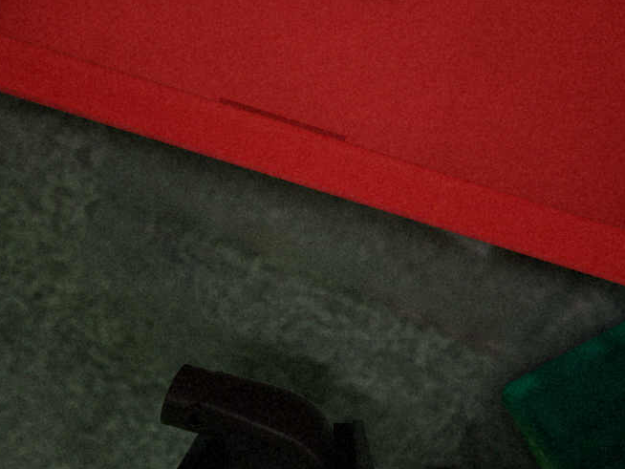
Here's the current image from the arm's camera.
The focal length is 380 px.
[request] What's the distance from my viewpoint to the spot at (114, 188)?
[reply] 187 mm.
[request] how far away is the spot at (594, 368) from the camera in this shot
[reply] 164 mm.
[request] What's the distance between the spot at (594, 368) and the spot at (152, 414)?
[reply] 215 mm.
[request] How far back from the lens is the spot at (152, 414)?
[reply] 202 mm.
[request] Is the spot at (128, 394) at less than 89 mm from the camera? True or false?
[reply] False.
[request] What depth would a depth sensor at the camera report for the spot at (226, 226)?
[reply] 186 mm.
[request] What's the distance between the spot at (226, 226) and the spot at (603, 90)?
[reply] 186 mm.
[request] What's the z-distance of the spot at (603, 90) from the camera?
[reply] 163 mm.
